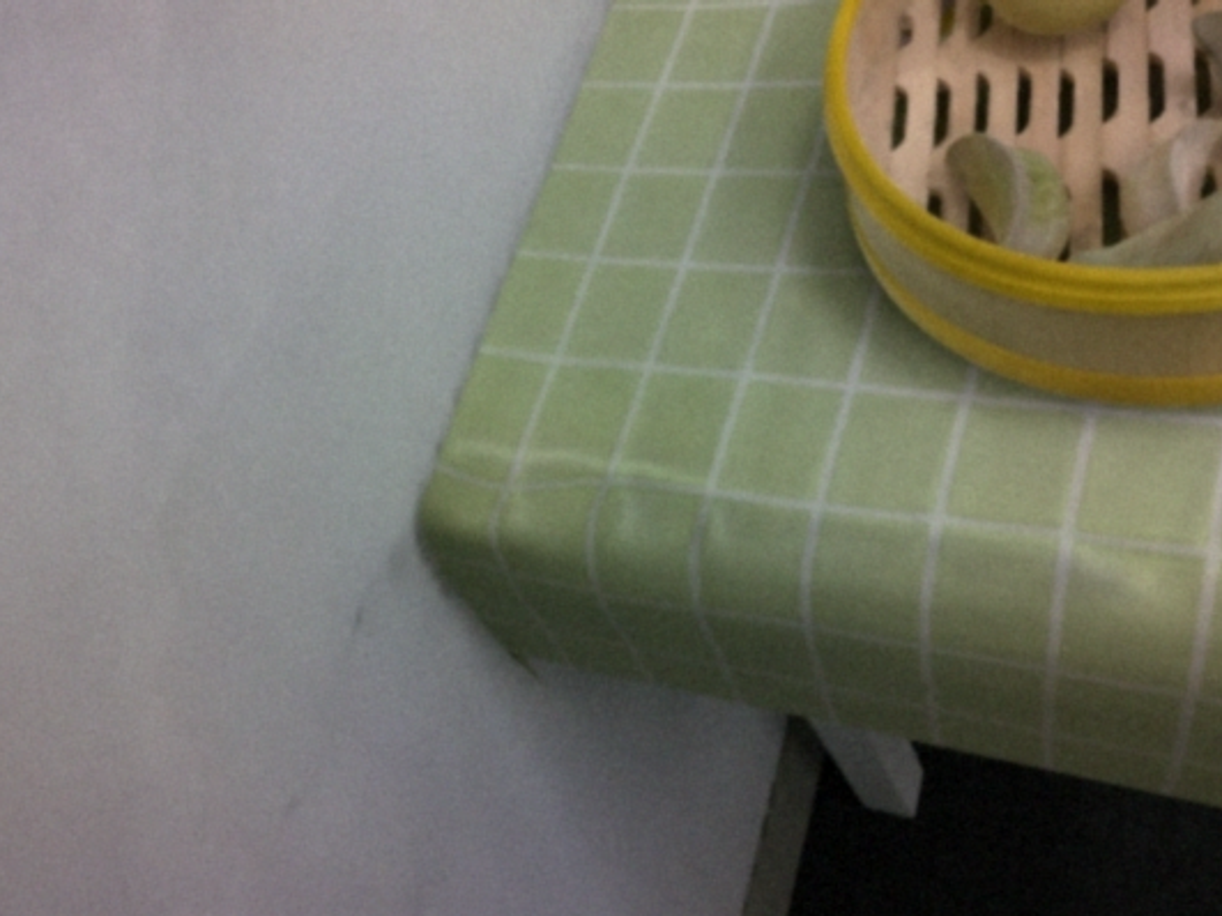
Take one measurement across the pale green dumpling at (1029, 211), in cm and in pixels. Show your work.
Physical size ≈ 4.7 cm
Endpoints: (979, 133), (1058, 255)
Size in pixels = √((1058 − 979)² + (255 − 133)²) = 145 px
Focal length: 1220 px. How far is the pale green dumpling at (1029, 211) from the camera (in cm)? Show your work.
Distance from the camera = focal length × physical size ÷ size in pixels = 1220 × 4.7 ÷ 145 = 39.5 cm
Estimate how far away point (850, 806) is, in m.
1.07
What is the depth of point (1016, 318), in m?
0.38
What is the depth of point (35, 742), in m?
0.34
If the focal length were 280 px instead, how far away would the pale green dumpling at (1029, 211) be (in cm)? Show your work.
Distance from the camera = focal length × physical size ÷ size in pixels = 280 × 4.7 ÷ 145 = 9.1 cm
